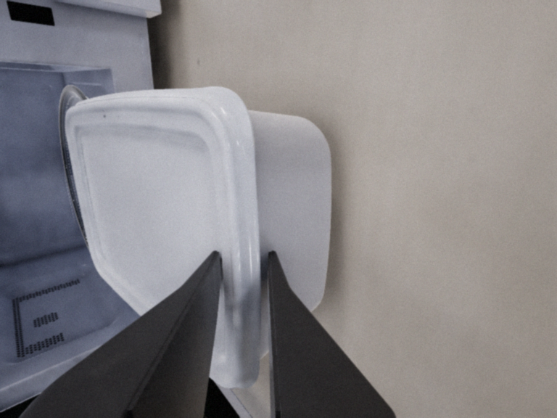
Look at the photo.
distance from fingertips to the white plastic container lid seen at 199,191 - 35 mm
left-right and up-down from the gripper's centerline to point 454,25 - right by 77 mm, then up by 90 mm
fingertip offset to point 120,194 - left by 82 mm, then up by 13 mm, then forward by 63 mm
